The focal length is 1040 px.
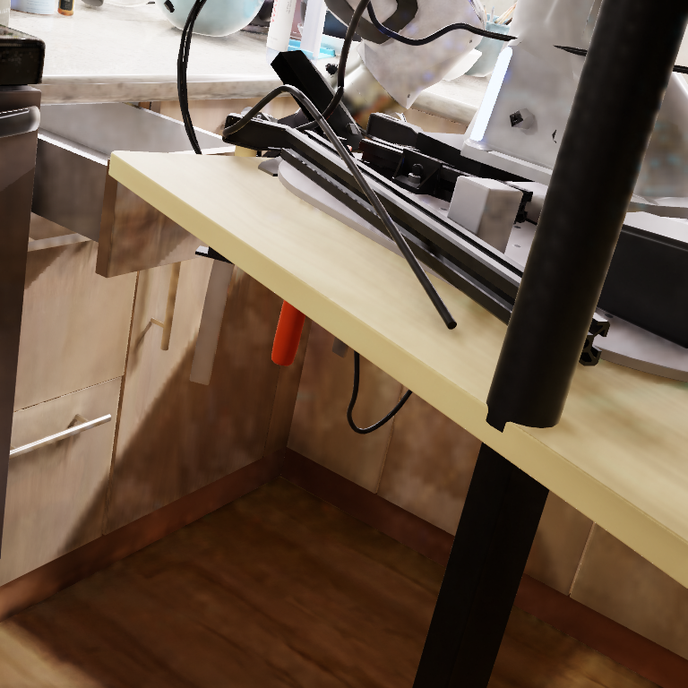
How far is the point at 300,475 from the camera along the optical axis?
2125 millimetres

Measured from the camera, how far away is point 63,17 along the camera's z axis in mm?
1643

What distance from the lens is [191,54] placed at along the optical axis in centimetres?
157.1

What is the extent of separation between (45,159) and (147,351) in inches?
19.56

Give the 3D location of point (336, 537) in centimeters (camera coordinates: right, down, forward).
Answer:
(-1.5, 37.1, 198.8)

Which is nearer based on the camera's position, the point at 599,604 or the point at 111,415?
the point at 111,415

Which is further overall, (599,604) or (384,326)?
(599,604)

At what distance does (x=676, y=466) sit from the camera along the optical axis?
0.460 metres

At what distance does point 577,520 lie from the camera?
176.4cm

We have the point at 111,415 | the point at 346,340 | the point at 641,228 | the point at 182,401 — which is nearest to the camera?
the point at 346,340

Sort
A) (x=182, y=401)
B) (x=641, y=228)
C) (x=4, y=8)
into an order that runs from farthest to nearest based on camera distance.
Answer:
(x=182, y=401)
(x=4, y=8)
(x=641, y=228)

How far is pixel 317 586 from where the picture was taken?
72.25 inches

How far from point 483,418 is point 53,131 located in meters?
1.179

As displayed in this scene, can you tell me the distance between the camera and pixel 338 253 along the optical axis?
25.75 inches

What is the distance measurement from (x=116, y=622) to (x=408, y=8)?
1060 mm

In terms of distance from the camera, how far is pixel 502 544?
3.740 ft

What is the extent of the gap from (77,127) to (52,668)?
785 millimetres

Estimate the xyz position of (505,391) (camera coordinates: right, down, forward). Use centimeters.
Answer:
(7.3, 2.1, 46.7)

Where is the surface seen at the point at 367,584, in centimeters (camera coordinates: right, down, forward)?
(4.3, 43.3, 187.1)

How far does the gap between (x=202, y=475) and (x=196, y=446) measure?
0.254 feet

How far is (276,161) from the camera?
0.851 metres

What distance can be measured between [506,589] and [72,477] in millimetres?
715

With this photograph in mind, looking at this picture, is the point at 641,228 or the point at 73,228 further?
the point at 73,228
